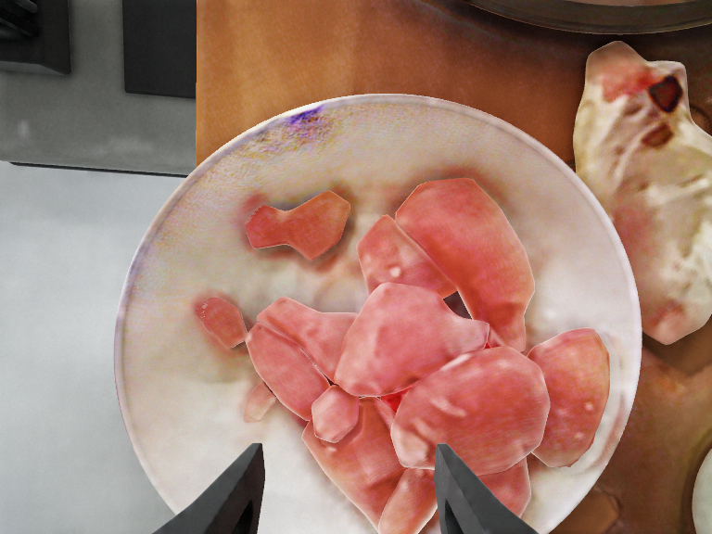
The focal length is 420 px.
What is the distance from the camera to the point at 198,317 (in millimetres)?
176

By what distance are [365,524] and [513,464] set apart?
8.0 cm

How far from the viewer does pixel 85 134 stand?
2.543 ft

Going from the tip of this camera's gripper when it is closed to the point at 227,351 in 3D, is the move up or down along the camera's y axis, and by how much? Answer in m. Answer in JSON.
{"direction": "up", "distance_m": 0.020}

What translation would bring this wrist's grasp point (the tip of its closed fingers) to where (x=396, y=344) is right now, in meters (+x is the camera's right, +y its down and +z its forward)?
(0.017, -0.029, 0.027)

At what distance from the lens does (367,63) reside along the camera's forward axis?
17.4cm

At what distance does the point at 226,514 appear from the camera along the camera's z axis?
9.2 cm

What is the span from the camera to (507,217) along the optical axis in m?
0.176

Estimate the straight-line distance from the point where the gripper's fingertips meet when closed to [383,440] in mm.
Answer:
53

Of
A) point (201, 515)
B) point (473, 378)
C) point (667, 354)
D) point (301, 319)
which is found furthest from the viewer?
point (667, 354)

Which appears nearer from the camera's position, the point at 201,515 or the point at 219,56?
the point at 201,515

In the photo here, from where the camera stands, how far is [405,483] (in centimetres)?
16.7

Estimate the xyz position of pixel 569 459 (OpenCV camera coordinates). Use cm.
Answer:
(8.9, 8.0, 17.4)

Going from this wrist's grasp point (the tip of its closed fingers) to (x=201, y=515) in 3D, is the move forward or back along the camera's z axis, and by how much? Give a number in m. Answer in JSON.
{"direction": "back", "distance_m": 0.040}

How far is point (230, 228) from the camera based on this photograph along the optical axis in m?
0.169

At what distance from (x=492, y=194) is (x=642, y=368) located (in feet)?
0.403

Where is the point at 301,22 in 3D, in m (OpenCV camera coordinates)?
(-0.022, -0.098, 0.169)

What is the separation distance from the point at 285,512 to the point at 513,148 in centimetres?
17.9

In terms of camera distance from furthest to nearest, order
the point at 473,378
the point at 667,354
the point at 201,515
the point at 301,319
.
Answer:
the point at 667,354, the point at 301,319, the point at 473,378, the point at 201,515

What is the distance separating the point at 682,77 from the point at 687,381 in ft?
0.473

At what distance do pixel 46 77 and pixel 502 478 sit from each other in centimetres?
95.0

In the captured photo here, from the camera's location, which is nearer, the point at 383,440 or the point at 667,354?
the point at 383,440

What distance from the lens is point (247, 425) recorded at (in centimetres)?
19.0

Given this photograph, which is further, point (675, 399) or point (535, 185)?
point (675, 399)

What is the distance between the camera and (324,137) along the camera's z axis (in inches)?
6.09

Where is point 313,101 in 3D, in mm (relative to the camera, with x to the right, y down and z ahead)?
(-18, -69, 175)

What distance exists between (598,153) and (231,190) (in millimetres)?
151
